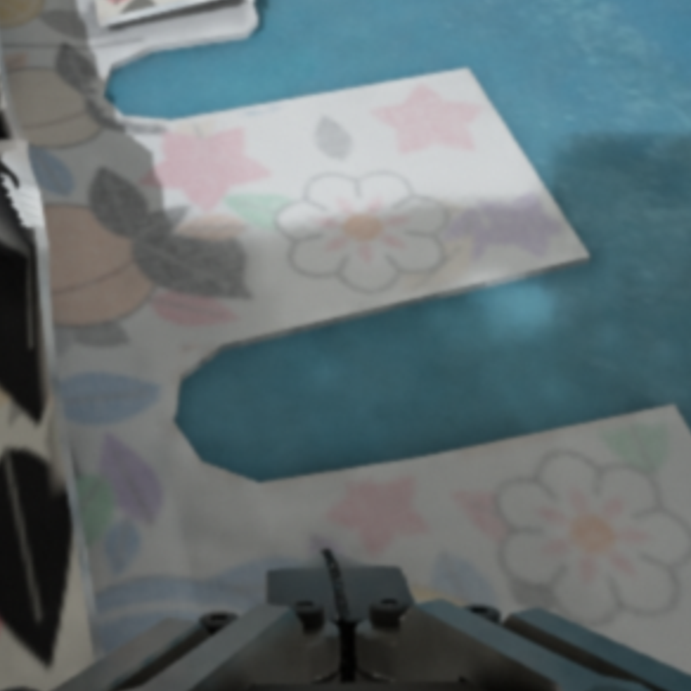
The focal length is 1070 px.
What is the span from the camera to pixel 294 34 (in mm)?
383

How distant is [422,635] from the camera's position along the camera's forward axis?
0.147 m

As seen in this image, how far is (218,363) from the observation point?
0.930ft

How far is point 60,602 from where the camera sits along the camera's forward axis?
185 millimetres

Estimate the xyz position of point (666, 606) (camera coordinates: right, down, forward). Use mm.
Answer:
(70, 57, 240)

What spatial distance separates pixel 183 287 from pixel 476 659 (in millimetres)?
181

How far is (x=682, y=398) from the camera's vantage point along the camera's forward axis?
0.281 meters

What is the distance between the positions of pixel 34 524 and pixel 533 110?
229mm

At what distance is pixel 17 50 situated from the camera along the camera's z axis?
13.91 inches

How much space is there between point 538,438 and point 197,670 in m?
0.156

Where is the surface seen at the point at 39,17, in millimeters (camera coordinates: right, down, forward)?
(-108, -115, 368)

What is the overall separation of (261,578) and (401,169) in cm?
14.5

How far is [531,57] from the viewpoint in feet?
1.232

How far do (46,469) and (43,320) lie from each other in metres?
0.034

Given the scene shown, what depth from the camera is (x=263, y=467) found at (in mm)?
264

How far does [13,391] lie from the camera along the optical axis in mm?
216

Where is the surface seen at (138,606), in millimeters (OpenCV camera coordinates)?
(-45, 57, 231)
